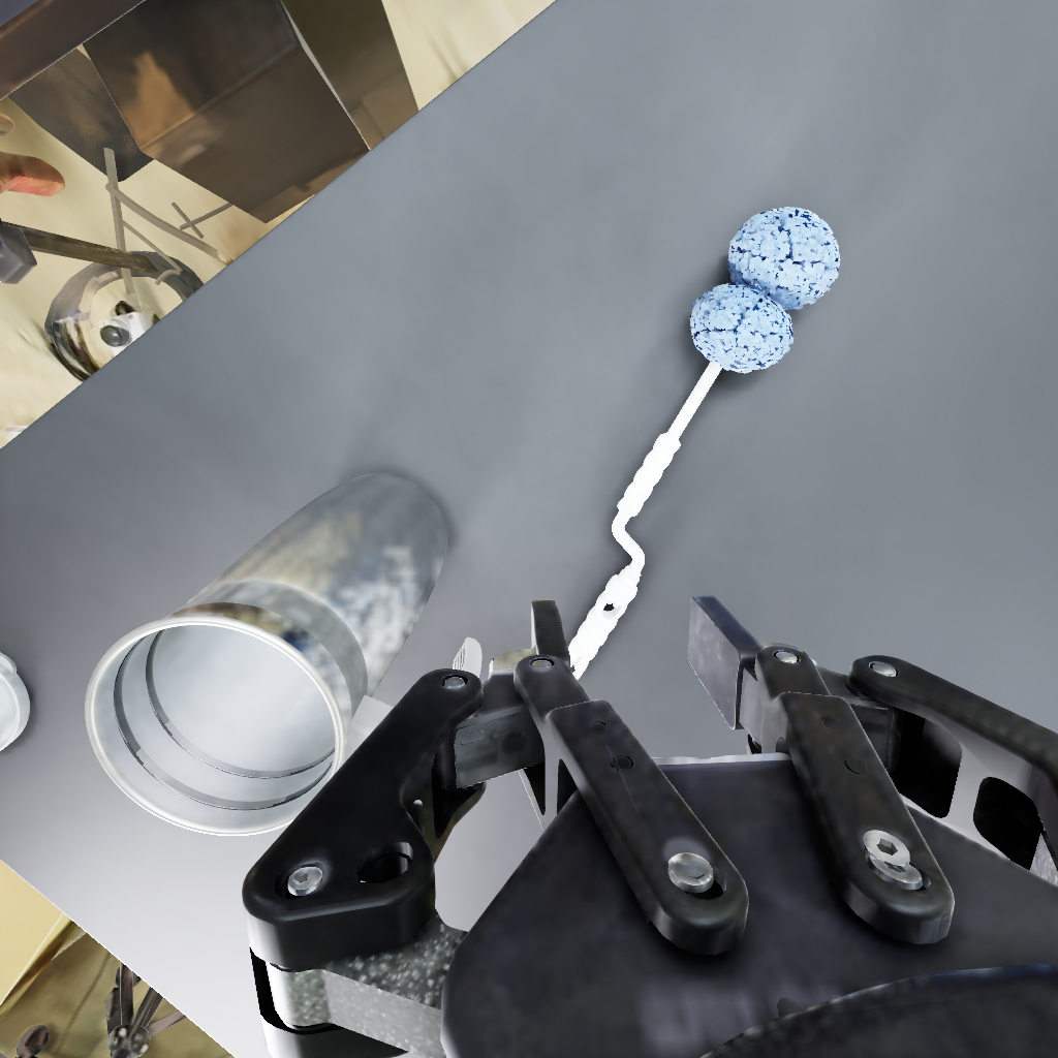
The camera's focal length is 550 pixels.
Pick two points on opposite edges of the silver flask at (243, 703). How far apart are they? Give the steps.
Physical size ≈ 18.3 cm
Opposite edges: (122, 791), (444, 558)
Size in the image = √((444 − 122)² + (791 − 558)²) = 397 px
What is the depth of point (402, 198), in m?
0.34
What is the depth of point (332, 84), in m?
0.57
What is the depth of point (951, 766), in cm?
11.0
